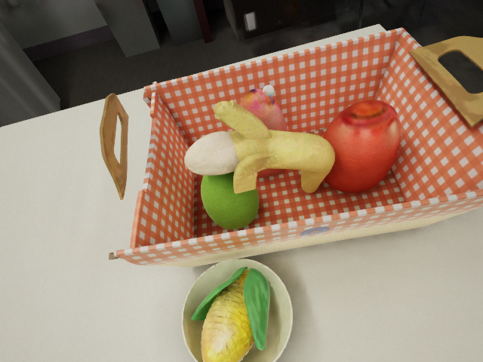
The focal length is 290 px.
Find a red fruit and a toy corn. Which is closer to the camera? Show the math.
Red fruit: at (352, 171), depth: about 25.5 cm
Toy corn: at (235, 322), depth: about 19.9 cm
Depths: 19.9 < 25.5
Closer to the camera: toy corn
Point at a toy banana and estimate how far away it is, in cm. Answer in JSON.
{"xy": [297, 151], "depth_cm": 21.4}
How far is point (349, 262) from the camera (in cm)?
26.0
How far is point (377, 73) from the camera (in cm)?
30.4
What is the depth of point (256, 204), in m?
0.270
